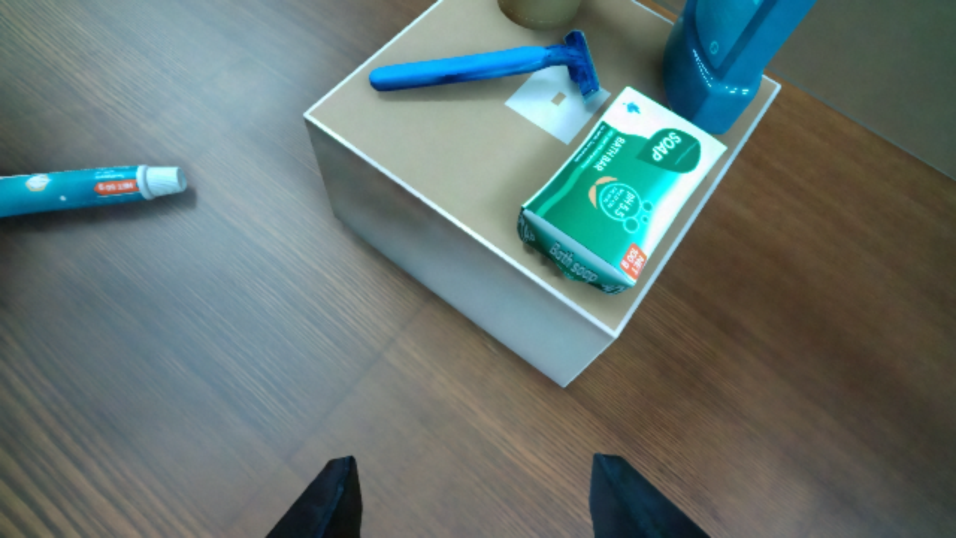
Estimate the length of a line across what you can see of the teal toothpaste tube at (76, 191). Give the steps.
True span: about 2.3 cm
Edge pixels: (74, 170), (78, 209)
Apparent span = sqrt((78 - 74)^2 + (209 - 170)^2) = 39 px
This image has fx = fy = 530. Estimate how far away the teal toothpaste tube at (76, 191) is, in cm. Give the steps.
Depth = focal length * true span / apparent span = 530 * 2.3 / 39 = 31.3 cm
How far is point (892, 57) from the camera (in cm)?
38.2
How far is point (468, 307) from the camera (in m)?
0.32
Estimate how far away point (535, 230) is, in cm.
22.2
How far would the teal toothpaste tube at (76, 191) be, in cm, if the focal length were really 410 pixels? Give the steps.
Depth = focal length * true span / apparent span = 410 * 2.3 / 39 = 24.2 cm
